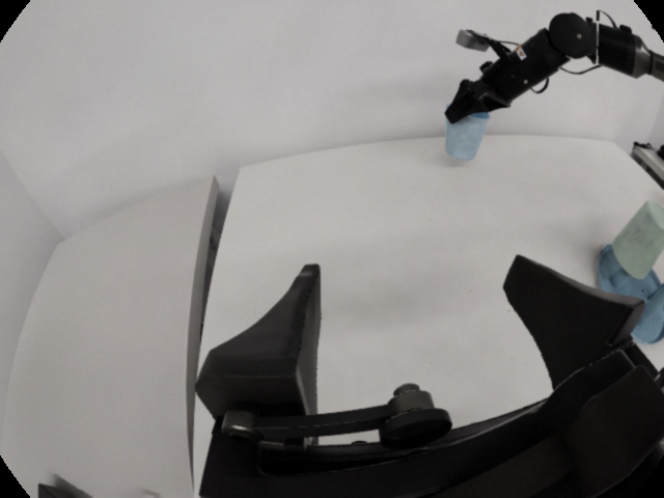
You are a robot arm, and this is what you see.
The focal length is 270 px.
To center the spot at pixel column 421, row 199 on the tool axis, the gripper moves 9.9 centimetres to the right and 5.0 centimetres down.
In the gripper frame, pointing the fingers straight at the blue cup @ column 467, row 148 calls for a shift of 17.6 centimetres to the right and 3.5 centimetres up.
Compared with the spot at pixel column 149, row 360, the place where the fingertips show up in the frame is higher.
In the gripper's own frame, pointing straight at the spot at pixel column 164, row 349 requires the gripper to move down.
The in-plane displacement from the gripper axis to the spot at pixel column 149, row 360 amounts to 28.4 centimetres to the left and 19.4 centimetres down.
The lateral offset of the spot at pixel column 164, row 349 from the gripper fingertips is 26.1 centimetres to the left.
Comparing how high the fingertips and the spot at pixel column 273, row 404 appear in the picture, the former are higher.
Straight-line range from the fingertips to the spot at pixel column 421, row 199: 31.1 centimetres.
